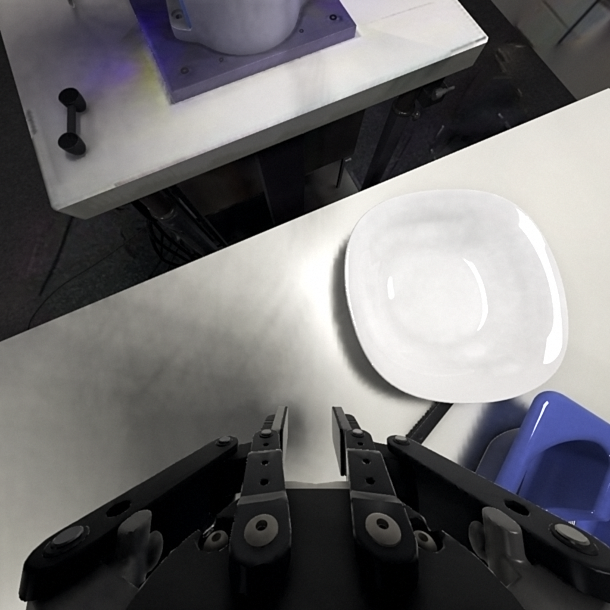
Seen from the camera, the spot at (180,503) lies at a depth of six centimetres.
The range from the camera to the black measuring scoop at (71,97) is twenty-four centimetres.
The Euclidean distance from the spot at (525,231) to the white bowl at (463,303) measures nine centimetres.
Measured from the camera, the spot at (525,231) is twenty centimetres away.
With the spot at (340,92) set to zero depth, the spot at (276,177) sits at sixteen centimetres.
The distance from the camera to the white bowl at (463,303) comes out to twenty-two centimetres.
